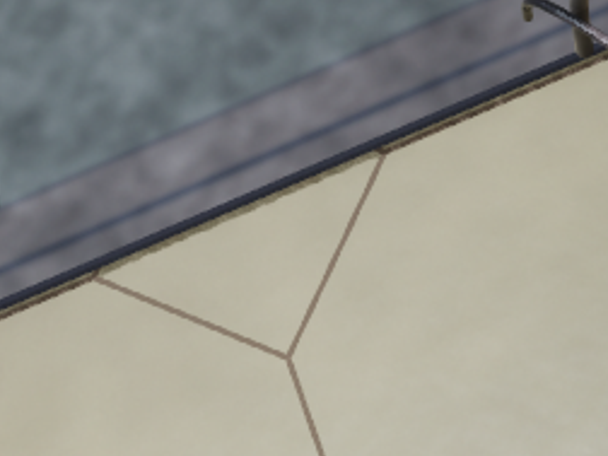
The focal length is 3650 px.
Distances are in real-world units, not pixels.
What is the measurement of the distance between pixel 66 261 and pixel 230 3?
24.9cm

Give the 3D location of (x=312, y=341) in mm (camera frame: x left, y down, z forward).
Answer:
(-7, 90, 2886)

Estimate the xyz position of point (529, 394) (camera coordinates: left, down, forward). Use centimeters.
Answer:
(-17.5, 12.9, 282.1)

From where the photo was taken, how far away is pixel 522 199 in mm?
2870

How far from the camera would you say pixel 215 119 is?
2949mm

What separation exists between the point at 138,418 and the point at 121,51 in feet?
1.01

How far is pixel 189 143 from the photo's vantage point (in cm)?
294.9

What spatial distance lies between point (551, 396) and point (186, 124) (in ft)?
1.26

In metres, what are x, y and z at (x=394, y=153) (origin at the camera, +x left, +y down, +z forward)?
(-0.072, -0.060, 2.913)

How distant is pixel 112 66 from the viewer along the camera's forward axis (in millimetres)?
2990

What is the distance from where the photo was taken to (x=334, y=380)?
9.418 feet

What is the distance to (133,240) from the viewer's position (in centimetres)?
293.8

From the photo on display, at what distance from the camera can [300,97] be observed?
2933mm

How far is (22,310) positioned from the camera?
296.5cm

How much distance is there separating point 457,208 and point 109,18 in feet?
1.13

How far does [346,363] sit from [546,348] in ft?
0.53

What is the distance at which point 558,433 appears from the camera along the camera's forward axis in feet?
9.20

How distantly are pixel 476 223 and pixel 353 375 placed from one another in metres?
0.15
